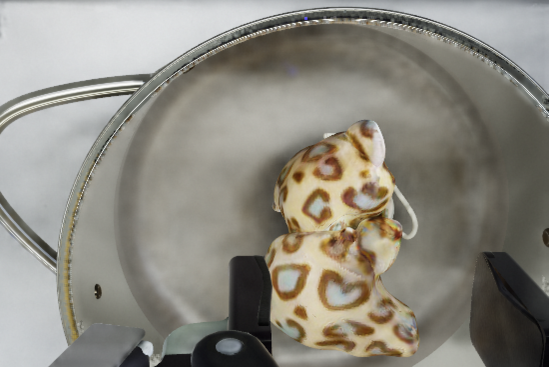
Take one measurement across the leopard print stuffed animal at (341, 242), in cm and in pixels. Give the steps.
Real size ≈ 5.9 cm
Opposite edges: (340, 132), (342, 351)
Apparent size = √((342 - 340)² + (351 - 132)²) = 219 px
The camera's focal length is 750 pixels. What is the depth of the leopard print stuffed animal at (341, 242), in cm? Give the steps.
Depth = focal length × real size / apparent size = 750 × 5.9 / 219 = 20.2 cm
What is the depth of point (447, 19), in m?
0.219
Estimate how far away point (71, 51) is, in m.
0.222
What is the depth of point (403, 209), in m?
0.235
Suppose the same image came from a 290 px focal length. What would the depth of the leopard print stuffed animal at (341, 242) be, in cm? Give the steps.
Depth = focal length × real size / apparent size = 290 × 5.9 / 219 = 7.8 cm
